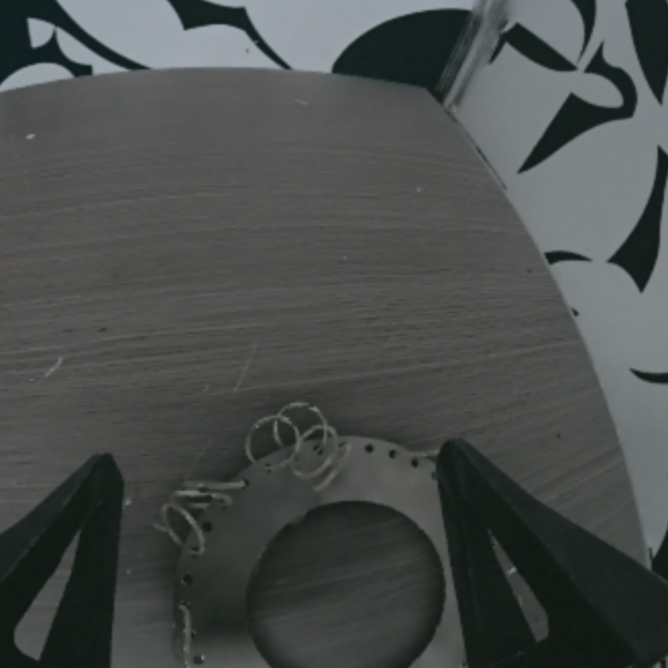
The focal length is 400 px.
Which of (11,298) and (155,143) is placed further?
(155,143)

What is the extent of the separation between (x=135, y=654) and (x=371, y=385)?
0.163 m

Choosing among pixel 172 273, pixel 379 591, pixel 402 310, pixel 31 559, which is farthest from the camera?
pixel 402 310

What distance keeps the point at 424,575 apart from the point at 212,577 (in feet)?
0.305

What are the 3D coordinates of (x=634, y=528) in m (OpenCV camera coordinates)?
(0.208, 0.128, 0.195)

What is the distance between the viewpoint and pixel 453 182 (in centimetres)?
30.1

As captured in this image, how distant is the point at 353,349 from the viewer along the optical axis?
0.656 ft

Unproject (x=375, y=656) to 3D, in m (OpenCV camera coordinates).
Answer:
(0.022, 0.137, 0.131)

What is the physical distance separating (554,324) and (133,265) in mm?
272

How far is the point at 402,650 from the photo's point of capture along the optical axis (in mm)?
135

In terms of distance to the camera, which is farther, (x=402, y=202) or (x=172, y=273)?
(x=402, y=202)

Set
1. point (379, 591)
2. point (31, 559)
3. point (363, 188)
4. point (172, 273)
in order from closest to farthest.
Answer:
1. point (31, 559)
2. point (379, 591)
3. point (172, 273)
4. point (363, 188)

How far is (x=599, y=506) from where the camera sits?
196mm

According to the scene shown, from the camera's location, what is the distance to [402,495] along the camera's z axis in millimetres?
161

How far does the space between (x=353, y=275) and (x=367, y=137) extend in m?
0.153

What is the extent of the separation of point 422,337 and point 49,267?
0.209m

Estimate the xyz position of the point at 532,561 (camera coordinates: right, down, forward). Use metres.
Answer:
(0.038, 0.041, 0.059)

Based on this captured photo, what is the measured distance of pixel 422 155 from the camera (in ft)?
1.016

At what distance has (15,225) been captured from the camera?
0.180 meters

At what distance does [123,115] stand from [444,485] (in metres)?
0.328

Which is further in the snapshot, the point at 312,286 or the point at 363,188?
the point at 363,188

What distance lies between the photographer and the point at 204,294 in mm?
192

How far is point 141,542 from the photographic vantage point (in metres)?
0.130
